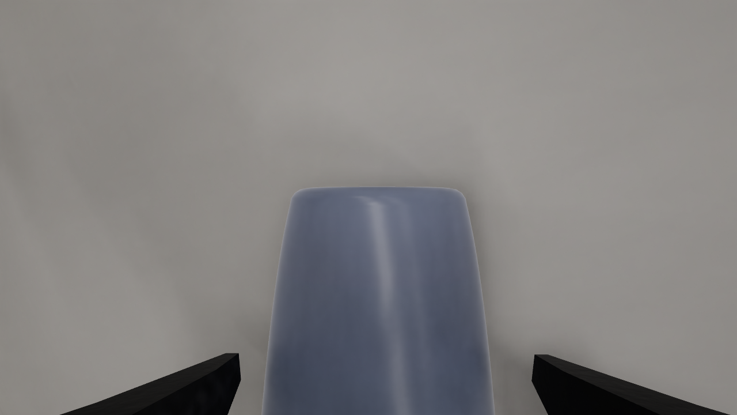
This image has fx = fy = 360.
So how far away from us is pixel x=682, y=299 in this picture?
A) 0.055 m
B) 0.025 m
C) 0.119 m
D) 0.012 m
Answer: C)
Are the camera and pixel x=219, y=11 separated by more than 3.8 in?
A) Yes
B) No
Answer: A)
